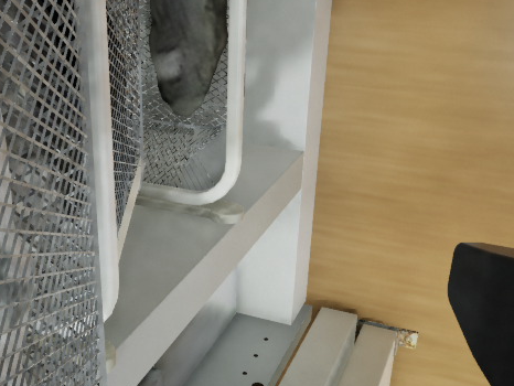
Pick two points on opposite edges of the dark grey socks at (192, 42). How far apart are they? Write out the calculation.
Physical size ~ 6.5 cm
Endpoints: (149, 41), (227, 43)
Apparent size = sqrt((227 - 149)**2 + (43 - 41)**2) = 78 px
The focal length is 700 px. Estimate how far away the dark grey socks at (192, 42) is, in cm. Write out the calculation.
Distance = focal length * physical size / apparent size = 700 * 6.5 / 78 = 58.3 cm
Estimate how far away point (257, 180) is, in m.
0.59
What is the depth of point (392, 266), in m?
0.73
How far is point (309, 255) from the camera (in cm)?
76.7
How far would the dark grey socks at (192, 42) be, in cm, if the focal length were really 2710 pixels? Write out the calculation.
Distance = focal length * physical size / apparent size = 2710 * 6.5 / 78 = 225.8 cm
